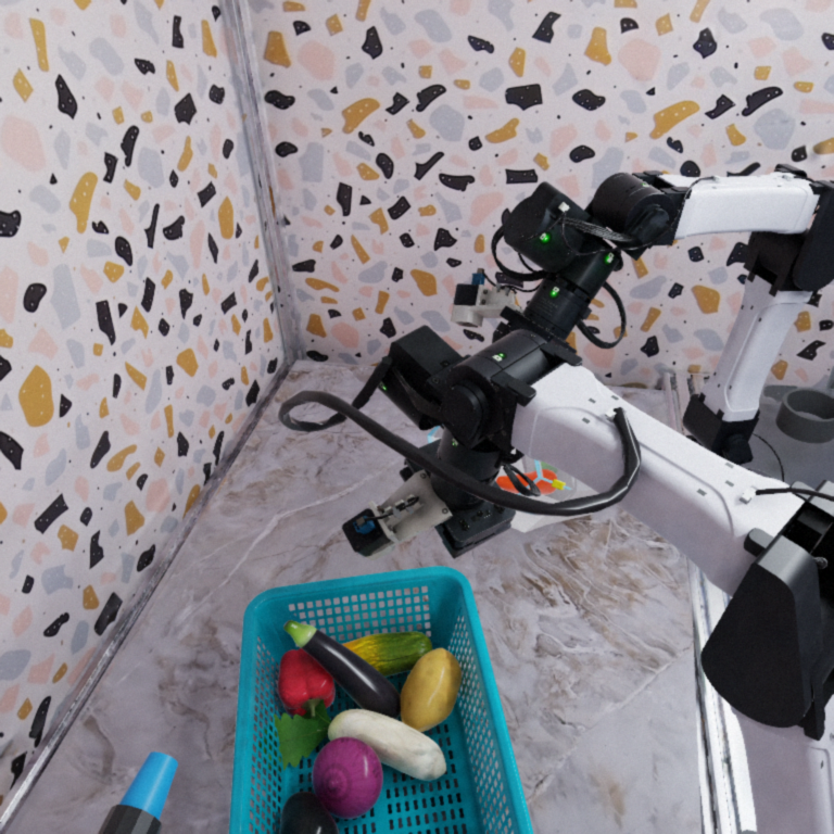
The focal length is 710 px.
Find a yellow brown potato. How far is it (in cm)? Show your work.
Pixel: (424, 694)
Edge pixels: (407, 678), (456, 702)
Span in the image = √((456 − 407)² + (702 − 678)²) = 55 px
True span ≈ 5.9 cm
Depth = focal length × true span / span in the image = 710 × 5.9 / 55 = 76.2 cm
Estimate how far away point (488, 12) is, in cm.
106.0
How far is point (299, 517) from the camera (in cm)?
106.7
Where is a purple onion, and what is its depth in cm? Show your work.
Pixel: (349, 759)
Edge pixels: (324, 746), (371, 807)
Span in the image = √((371 − 324)² + (807 − 746)²) = 77 px
True span ≈ 7.4 cm
Depth = focal length × true span / span in the image = 710 × 7.4 / 77 = 68.2 cm
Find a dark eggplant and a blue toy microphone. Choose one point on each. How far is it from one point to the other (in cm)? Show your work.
Dark eggplant: at (365, 678), depth ≈ 77.7 cm
Blue toy microphone: at (153, 797), depth ≈ 47.3 cm
Gap in the image plane ≈ 12.3 cm
Depth gap = 77.7 − 47.3 = 30.4 cm
Total distance = √(gap in the image plane² + depth gap²) = √(12.3² + 30.4²) = 32.8 cm
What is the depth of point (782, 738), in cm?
44.6
